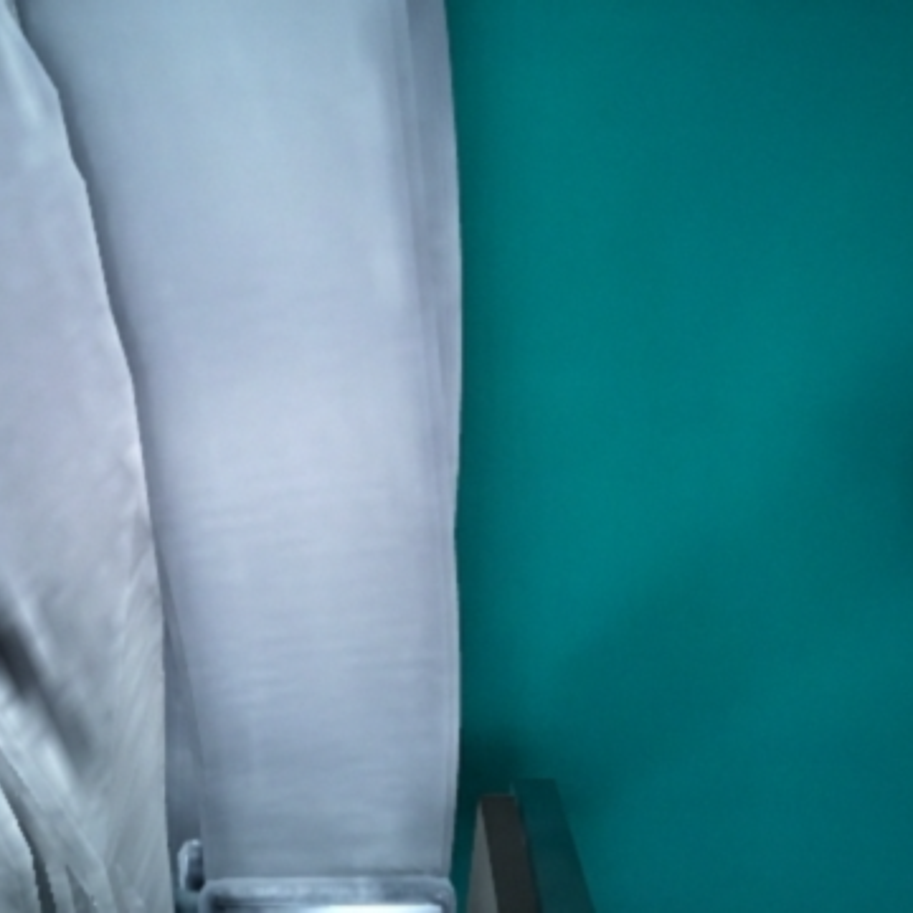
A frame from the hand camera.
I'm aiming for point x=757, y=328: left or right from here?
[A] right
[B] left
A
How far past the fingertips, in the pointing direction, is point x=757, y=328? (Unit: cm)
0.7cm
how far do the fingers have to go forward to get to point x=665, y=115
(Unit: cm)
0.7cm
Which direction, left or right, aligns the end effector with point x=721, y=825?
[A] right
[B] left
A
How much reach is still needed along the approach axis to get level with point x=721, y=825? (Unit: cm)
0.7cm
